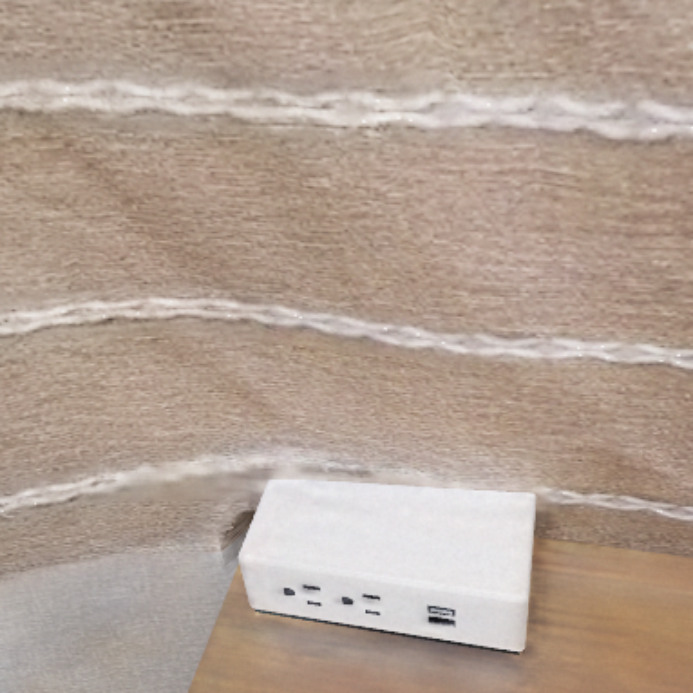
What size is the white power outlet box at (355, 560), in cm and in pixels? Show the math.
Actual span: about 13.9 cm
Edge pixels: (238, 551), (529, 574)
Apparent span = sqrt((529 - 238)^2 + (574 - 551)^2) = 292 px
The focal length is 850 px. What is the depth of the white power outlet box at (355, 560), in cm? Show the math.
Depth = focal length * actual span / apparent span = 850 * 13.9 / 292 = 40.5 cm
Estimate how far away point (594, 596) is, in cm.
43.3
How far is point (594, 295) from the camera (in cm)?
33.1
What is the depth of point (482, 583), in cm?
39.1
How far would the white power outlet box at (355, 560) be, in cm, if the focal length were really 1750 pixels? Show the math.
Depth = focal length * actual span / apparent span = 1750 * 13.9 / 292 = 83.3 cm
